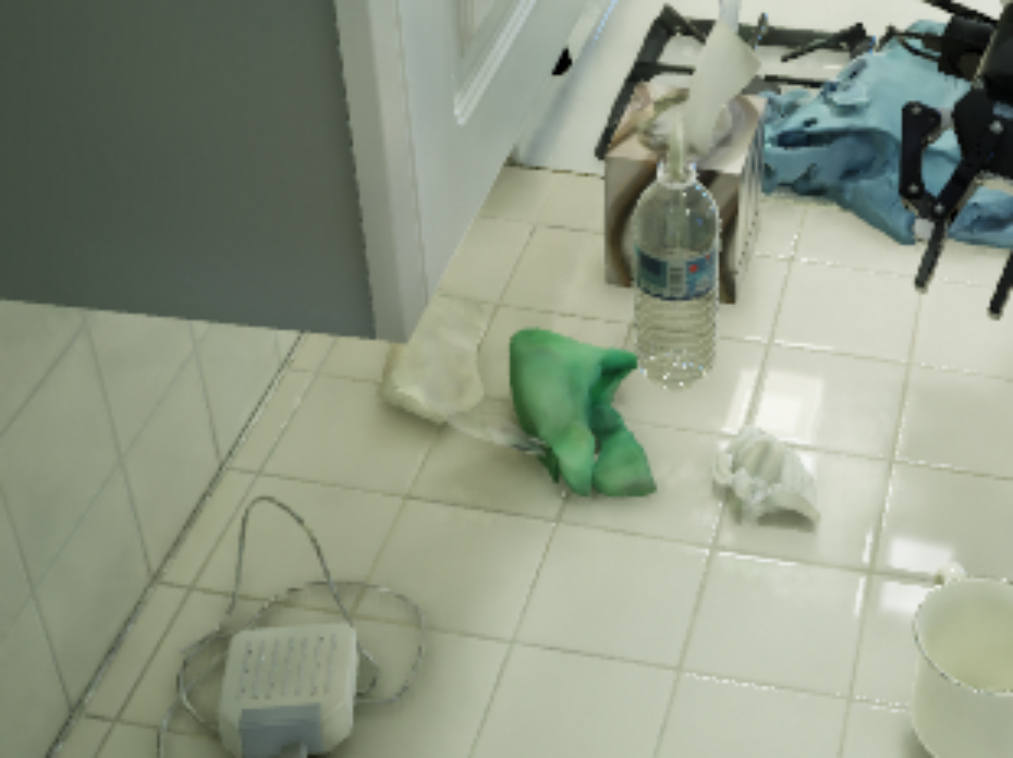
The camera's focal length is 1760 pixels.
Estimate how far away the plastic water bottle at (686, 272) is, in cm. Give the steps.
True span ≈ 6.1 cm
Endpoints: (633, 272), (718, 272)
Span in the image = 718 - 633 = 85 px
Distance = focal length × true span / span in the image = 1760 × 6.1 / 85 = 126.3 cm
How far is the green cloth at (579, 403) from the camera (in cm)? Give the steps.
True span ≈ 10.6 cm
Endpoints: (545, 466), (611, 346)
Span in the image = √((611 - 545)² + (466 - 346)²) = 137 px
Distance = focal length × true span / span in the image = 1760 × 10.6 / 137 = 136.2 cm
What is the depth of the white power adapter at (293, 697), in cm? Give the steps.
True span ≈ 8.1 cm
Endpoints: (219, 697), (352, 697)
Span in the image = 352 - 219 = 133 px
Distance = focal length × true span / span in the image = 1760 × 8.1 / 133 = 107.2 cm
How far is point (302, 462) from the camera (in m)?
1.27
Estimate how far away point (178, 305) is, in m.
0.69
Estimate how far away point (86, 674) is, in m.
1.11
